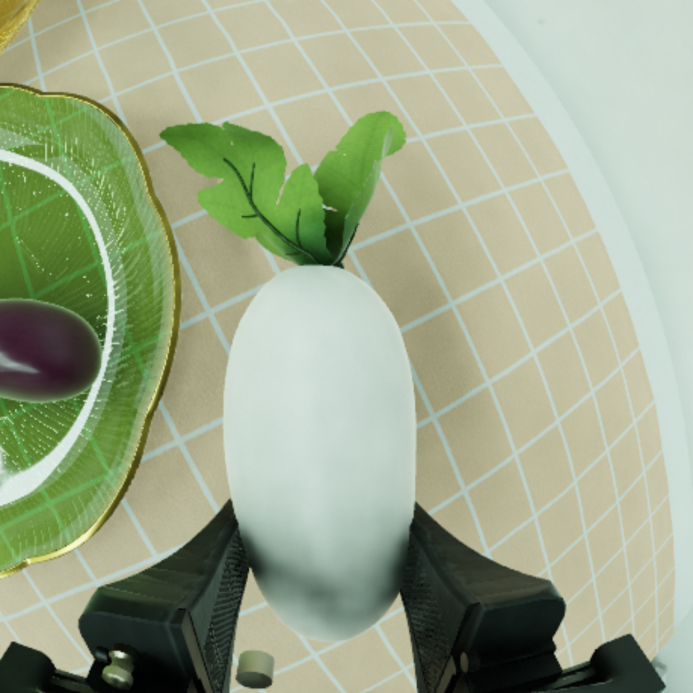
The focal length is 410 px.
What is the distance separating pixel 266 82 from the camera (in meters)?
0.206

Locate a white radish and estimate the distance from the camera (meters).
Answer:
[332,529], 0.096 meters

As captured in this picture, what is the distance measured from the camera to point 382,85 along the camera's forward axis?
0.227 m

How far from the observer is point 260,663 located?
0.050 metres

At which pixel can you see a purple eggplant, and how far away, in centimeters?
(26,329), 12.4 centimeters

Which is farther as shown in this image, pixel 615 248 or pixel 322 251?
pixel 615 248

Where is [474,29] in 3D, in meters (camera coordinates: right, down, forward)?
(0.111, -0.259, 0.258)

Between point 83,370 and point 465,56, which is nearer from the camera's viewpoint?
point 83,370

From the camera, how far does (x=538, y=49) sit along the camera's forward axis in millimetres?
263

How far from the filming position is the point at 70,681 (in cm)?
5.4

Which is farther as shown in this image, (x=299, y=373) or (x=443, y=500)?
(x=443, y=500)

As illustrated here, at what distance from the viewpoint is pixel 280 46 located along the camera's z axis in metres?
0.211

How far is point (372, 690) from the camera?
0.642 ft

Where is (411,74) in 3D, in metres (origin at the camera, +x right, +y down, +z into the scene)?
(0.047, -0.182, 0.234)

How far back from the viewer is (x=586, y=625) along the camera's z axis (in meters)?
0.247

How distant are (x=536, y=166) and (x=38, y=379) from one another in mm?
319

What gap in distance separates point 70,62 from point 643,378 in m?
0.468

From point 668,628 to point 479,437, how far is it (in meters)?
0.403

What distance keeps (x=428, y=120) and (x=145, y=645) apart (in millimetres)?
282
